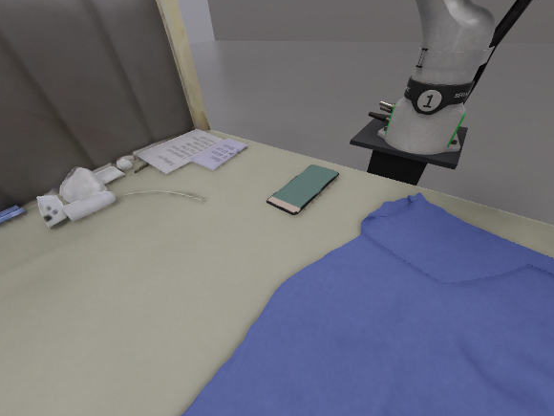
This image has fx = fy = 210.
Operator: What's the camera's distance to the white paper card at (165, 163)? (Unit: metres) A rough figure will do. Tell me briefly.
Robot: 0.55 meters, roughly.
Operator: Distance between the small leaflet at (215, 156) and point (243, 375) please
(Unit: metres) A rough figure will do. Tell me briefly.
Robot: 0.49 meters
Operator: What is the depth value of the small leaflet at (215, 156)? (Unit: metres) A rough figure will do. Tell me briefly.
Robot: 0.57 meters.
